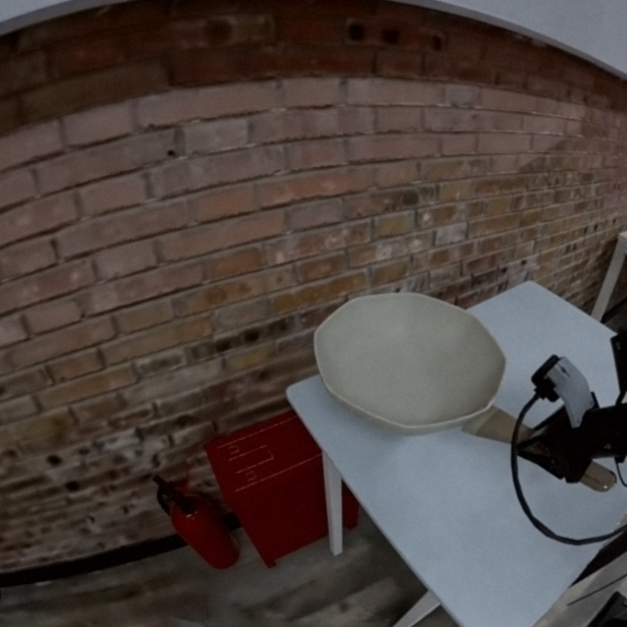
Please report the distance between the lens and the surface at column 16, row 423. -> About 63.7 centimeters.
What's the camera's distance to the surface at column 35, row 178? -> That's 45.8 centimeters.
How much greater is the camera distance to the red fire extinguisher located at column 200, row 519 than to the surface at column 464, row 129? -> The red fire extinguisher located at column 200, row 519 sits 11.6 centimeters further back.
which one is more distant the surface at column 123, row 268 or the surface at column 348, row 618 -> The surface at column 348, row 618 is further away.
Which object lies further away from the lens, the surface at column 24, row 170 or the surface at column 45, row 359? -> The surface at column 45, row 359.
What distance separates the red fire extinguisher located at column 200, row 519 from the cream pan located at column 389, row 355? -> approx 66.8 centimeters
